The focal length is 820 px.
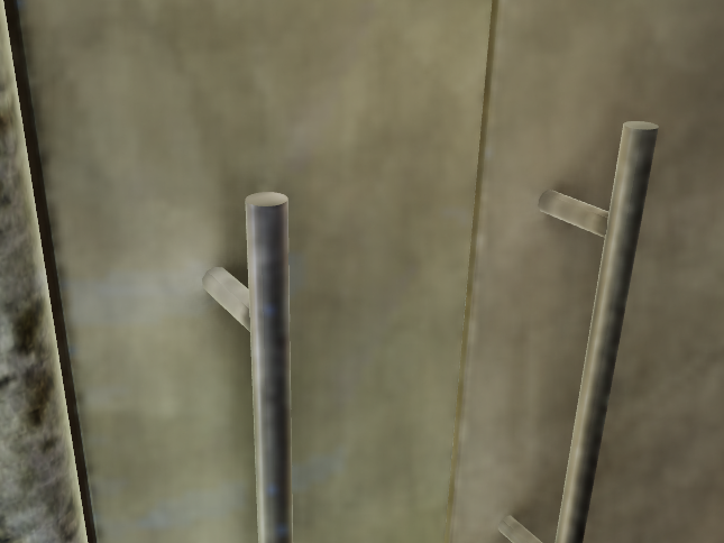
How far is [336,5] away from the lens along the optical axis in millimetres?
212

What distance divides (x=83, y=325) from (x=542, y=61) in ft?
0.519

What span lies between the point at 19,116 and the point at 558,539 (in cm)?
24.4

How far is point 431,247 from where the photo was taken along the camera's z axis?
0.859 ft

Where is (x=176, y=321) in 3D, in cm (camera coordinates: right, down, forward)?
(-5.0, 1.3, 21.9)

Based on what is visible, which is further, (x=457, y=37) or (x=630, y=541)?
(x=630, y=541)

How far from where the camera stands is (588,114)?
0.280m

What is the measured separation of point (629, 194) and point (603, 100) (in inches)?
1.82

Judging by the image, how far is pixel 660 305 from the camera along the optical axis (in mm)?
345

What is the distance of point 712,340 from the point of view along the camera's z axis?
378 mm

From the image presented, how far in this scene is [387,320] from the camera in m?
0.263

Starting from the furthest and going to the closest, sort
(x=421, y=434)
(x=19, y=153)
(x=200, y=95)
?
(x=421, y=434) → (x=200, y=95) → (x=19, y=153)

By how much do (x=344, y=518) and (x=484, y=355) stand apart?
0.076 meters

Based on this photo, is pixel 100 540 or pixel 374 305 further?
pixel 374 305

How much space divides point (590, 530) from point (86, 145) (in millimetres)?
295

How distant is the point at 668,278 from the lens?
34.1 cm

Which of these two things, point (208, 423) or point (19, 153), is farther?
point (208, 423)

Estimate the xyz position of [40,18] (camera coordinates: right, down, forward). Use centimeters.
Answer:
(-6.9, -5.4, 17.3)

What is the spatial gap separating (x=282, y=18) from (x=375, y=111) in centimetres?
4.0

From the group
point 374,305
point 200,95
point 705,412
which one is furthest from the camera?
point 705,412

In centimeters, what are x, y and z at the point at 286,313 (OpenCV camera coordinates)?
(-1.8, 1.0, 19.3)

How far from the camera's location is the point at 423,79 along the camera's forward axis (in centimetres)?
23.6

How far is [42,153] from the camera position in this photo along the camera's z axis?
184mm
